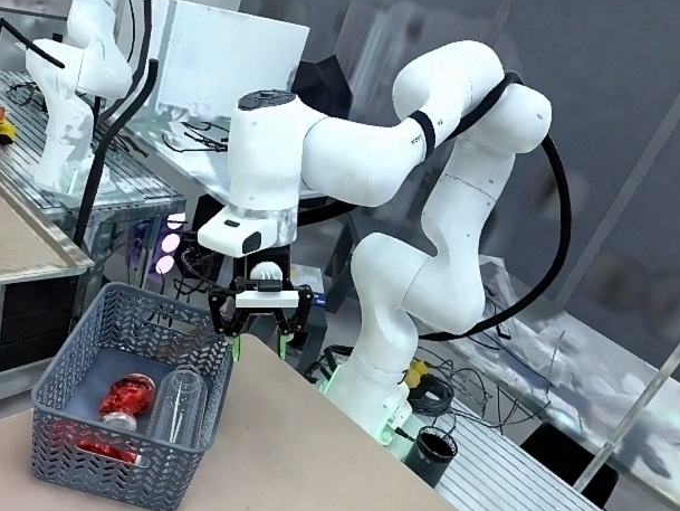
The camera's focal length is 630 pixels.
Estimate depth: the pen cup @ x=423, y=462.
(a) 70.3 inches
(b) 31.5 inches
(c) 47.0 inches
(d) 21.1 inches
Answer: c
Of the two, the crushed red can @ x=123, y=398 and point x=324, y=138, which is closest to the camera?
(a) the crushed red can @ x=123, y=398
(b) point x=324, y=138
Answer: b
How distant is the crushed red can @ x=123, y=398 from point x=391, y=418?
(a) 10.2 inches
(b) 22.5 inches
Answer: b
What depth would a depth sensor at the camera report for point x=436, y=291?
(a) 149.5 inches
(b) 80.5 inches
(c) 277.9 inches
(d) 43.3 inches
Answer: d
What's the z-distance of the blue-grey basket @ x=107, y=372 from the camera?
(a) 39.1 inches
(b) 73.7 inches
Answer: a
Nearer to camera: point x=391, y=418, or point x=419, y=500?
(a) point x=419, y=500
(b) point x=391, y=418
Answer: a
